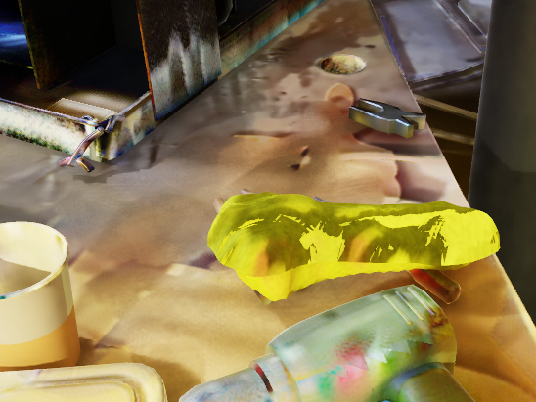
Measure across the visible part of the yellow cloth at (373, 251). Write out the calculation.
Physical size ≈ 18.6 cm
Edges: (207, 242), (482, 258)
Size in pixels = sqrt((482 - 207)^2 + (258 - 242)^2) = 275 px
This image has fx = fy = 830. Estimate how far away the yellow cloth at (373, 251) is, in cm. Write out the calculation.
Distance from the camera = focal length * physical size / size in pixels = 830 * 18.6 / 275 = 56.1 cm
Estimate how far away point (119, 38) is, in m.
0.91
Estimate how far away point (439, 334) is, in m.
0.47
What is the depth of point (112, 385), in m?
0.48
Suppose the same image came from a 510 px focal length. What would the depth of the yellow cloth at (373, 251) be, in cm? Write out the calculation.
Distance from the camera = focal length * physical size / size in pixels = 510 * 18.6 / 275 = 34.5 cm
